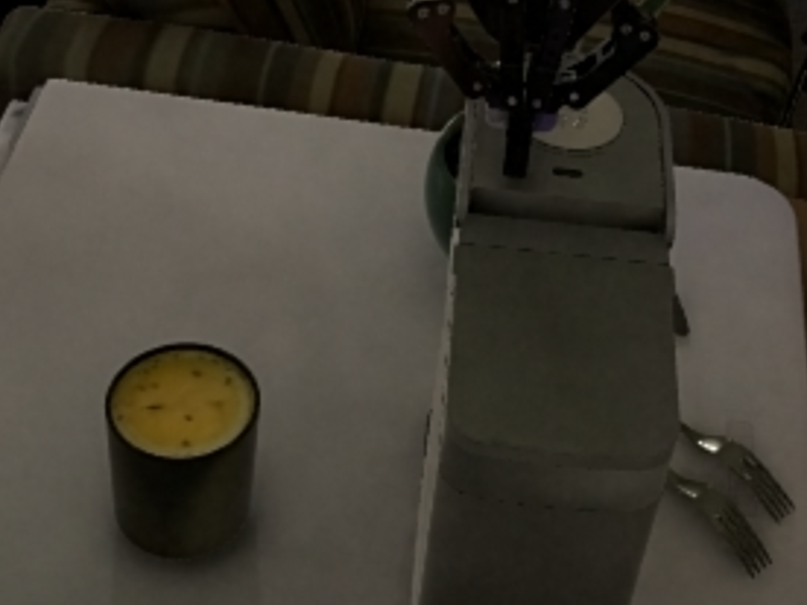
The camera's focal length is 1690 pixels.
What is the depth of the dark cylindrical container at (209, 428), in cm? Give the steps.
Real span ≈ 12.8 cm
Edge pixels: (182, 341), (182, 557)
Span in the image = 557 − 341 = 216 px
Distance = focal length × real span ÷ span in the image = 1690 × 12.8 ÷ 216 = 100.1 cm
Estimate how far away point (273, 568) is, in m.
1.026
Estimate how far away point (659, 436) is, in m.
0.768
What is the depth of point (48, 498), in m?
1.043
